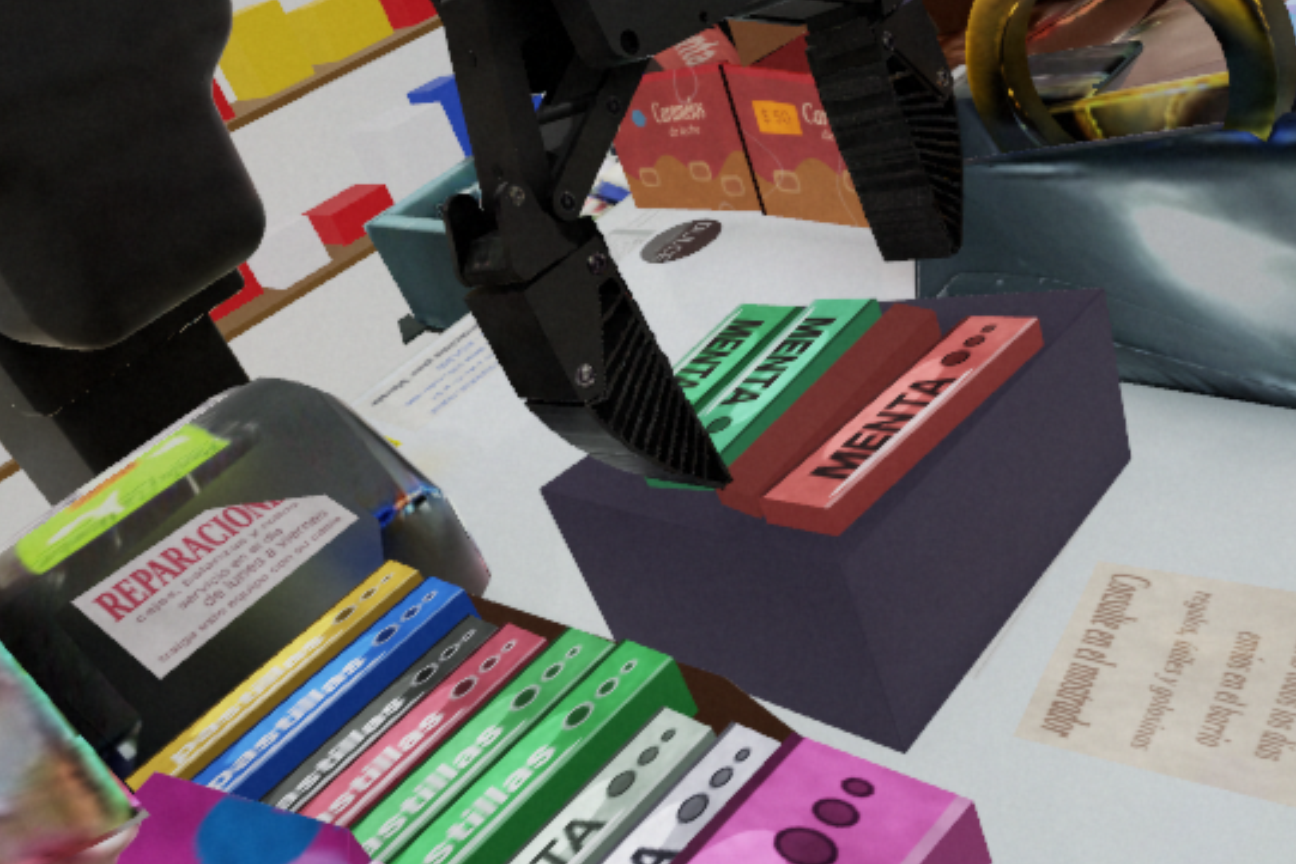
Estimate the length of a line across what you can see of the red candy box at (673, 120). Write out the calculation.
Real span ≈ 7.9 cm
Edge pixels: (663, 72), (694, 210)
Apparent span = sqrt((694 - 663)^2 + (210 - 72)^2) = 141 px
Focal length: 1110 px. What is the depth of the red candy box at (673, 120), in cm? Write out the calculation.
Distance = focal length * real span / apparent span = 1110 * 7.9 / 141 = 62.2 cm
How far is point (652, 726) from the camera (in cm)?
22.2
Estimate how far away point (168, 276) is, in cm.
72.9
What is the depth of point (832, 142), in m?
0.53
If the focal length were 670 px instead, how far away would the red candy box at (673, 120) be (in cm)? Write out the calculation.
Distance = focal length * real span / apparent span = 670 * 7.9 / 141 = 37.5 cm
